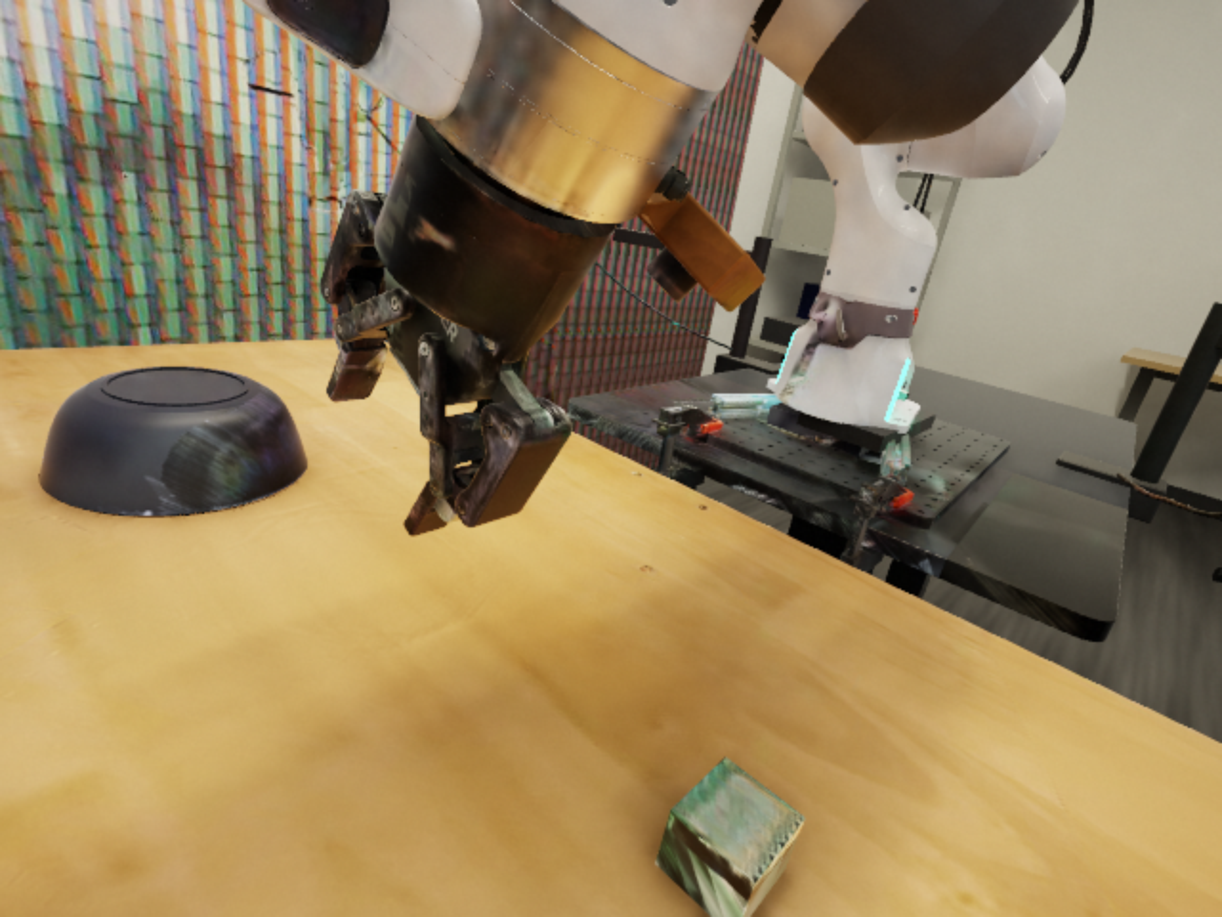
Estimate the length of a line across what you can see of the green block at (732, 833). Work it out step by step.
Real size ≈ 4.8 cm
Edges: (687, 893), (767, 788)
Size in the image = sqrt((767 - 687)^2 + (893 - 788)^2) = 132 px
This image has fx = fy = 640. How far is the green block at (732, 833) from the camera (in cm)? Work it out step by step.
Distance = focal length * real size / size in the image = 640 * 4.8 / 132 = 23.3 cm
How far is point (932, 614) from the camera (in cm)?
45.7
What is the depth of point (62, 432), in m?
0.42
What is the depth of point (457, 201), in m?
0.19
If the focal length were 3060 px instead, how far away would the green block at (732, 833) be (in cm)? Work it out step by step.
Distance = focal length * real size / size in the image = 3060 * 4.8 / 132 = 111.3 cm
